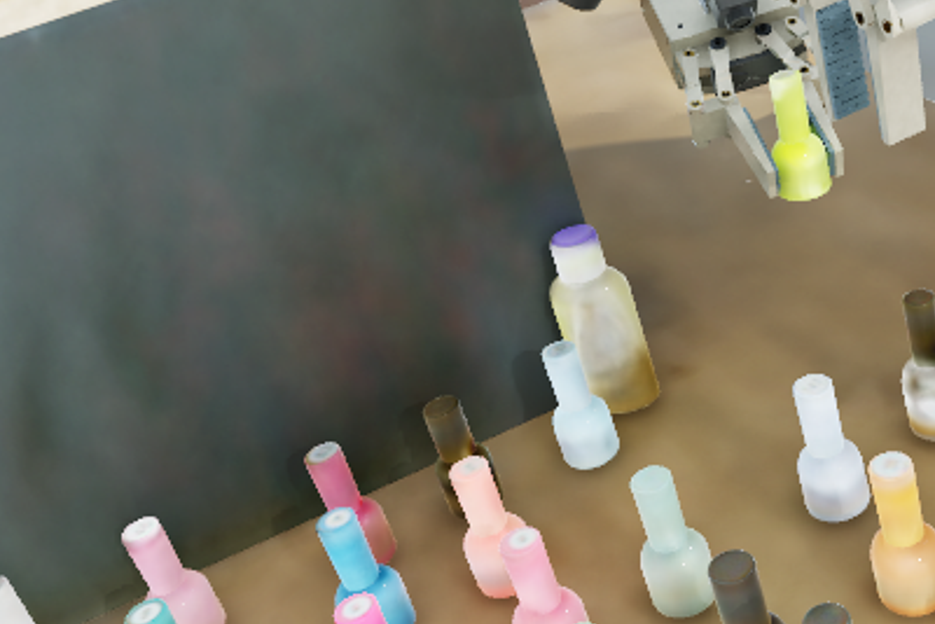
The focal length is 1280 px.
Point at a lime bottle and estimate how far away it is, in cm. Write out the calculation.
Position in the image: (807, 178)
Edge pixels: (797, 142), (806, 198)
Size in the image = sqrt((806 - 797)^2 + (198 - 142)^2) = 57 px
True size ≈ 3.1 cm
Depth = focal length * true size / size in the image = 1280 * 3.1 / 57 = 69.6 cm
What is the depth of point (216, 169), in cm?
59.4
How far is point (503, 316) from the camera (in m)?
0.683
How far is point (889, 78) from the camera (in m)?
0.551
